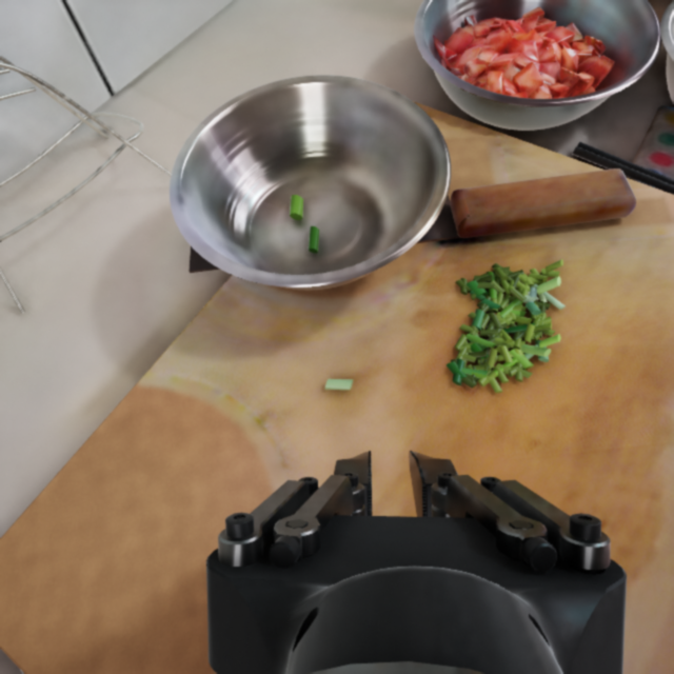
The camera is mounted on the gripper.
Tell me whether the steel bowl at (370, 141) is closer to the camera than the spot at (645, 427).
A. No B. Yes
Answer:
A. No
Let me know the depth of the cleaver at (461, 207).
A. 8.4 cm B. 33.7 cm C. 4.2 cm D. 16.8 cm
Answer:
B. 33.7 cm
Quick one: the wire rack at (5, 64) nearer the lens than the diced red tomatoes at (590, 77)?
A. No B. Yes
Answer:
B. Yes
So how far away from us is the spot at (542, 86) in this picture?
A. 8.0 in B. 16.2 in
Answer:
B. 16.2 in
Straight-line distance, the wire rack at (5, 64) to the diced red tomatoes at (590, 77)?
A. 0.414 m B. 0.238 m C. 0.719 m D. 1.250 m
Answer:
A. 0.414 m
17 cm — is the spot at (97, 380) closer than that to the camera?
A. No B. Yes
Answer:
A. No
